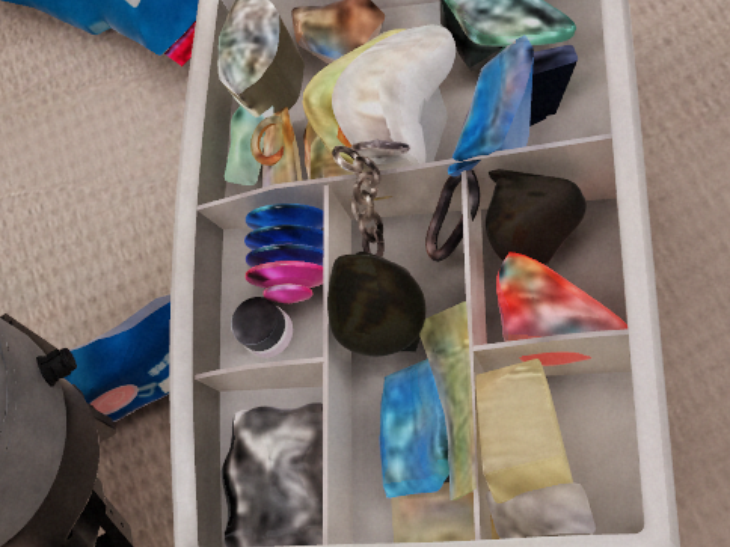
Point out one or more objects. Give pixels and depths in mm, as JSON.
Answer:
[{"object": "mottled chunk", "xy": [260, 30], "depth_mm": 425}]

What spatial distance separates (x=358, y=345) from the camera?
1.234 ft

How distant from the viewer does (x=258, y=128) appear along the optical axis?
43.5cm

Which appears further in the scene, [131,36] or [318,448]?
[131,36]

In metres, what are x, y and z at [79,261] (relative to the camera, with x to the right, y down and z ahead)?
(-0.153, -0.006, 0.666)

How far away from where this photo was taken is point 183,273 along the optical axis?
41.8cm

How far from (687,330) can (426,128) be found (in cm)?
23.3

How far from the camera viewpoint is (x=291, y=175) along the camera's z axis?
422mm

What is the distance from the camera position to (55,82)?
2.308 ft

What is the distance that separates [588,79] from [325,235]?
110 mm

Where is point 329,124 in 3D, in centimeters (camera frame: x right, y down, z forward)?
(-1.2, -5.0, 41.4)

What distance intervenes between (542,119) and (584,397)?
9.7 centimetres

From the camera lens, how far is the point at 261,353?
42.2 centimetres

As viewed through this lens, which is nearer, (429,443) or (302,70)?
(429,443)

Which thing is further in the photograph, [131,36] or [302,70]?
[131,36]

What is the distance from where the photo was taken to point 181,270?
16.48 inches

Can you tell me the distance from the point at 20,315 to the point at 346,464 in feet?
1.05

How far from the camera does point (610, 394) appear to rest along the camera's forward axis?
0.40 m
